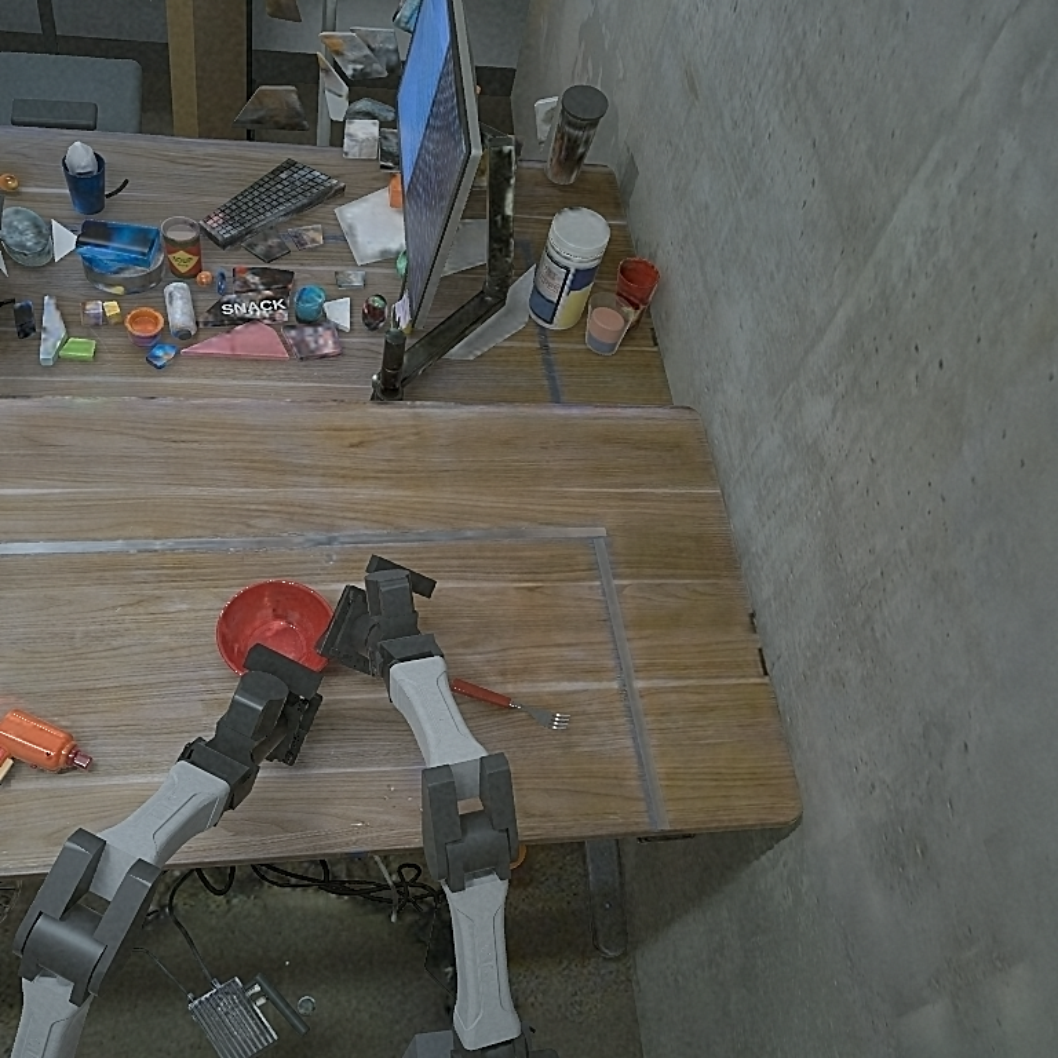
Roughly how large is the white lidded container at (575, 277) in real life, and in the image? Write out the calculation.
True size ~ 23.0 cm
Opposite edges: (548, 327), (587, 209)
Size in pixels = sqrt((587 - 548)**2 + (327 - 209)**2) = 124 px
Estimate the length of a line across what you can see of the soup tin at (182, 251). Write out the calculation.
True size ~ 11.0 cm
Opposite edges: (179, 216), (185, 279)
Size in pixels = sqrt((185 - 179)**2 + (279 - 216)**2) = 63 px
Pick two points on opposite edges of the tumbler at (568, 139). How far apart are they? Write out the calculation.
True size ~ 20.1 cm
Opposite edges: (551, 180), (591, 86)
Size in pixels = sqrt((591 - 551)**2 + (180 - 86)**2) = 102 px
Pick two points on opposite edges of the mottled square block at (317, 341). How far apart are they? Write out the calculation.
True size ~ 8.9 cm
Opposite edges: (288, 344), (338, 339)
Size in pixels = sqrt((338 - 288)**2 + (344 - 339)**2) = 50 px
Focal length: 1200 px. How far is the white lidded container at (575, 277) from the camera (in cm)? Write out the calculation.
Distance = focal length * true size / size in pixels = 1200 * 23.0 / 124 = 222.6 cm
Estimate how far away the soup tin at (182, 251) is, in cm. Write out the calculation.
Distance = focal length * true size / size in pixels = 1200 * 11.0 / 63 = 209.5 cm
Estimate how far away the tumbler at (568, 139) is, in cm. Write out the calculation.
Distance = focal length * true size / size in pixels = 1200 * 20.1 / 102 = 236.5 cm
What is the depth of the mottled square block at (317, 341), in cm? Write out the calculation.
Distance = focal length * true size / size in pixels = 1200 * 8.9 / 50 = 213.6 cm
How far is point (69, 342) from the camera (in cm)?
203.2
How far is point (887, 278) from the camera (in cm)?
150.6
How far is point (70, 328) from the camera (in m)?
2.064
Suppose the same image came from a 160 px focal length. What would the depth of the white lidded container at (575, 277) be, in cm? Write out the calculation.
Distance = focal length * true size / size in pixels = 160 * 23.0 / 124 = 29.7 cm
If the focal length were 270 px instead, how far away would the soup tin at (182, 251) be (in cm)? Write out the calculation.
Distance = focal length * true size / size in pixels = 270 * 11.0 / 63 = 47.1 cm
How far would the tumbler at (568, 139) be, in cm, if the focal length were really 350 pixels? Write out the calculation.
Distance = focal length * true size / size in pixels = 350 * 20.1 / 102 = 69.0 cm
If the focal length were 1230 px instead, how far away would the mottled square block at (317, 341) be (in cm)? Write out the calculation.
Distance = focal length * true size / size in pixels = 1230 * 8.9 / 50 = 218.9 cm
